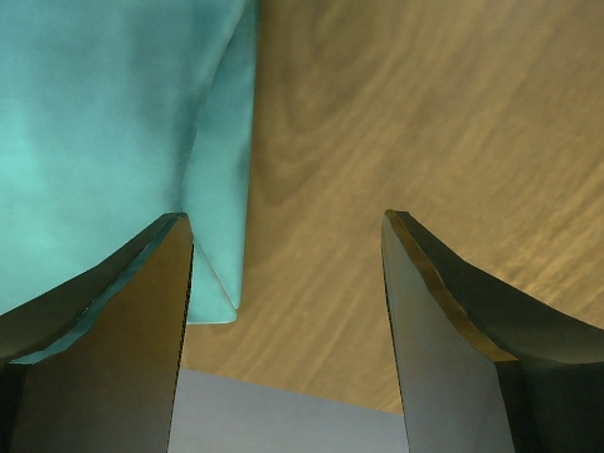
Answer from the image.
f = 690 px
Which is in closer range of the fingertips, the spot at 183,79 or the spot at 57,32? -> The spot at 183,79
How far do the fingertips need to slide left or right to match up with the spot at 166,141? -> 3.0 cm to the left
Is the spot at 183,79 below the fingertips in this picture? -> No
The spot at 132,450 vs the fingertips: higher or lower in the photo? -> Lower
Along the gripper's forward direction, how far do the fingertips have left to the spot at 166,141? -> 2.9 cm
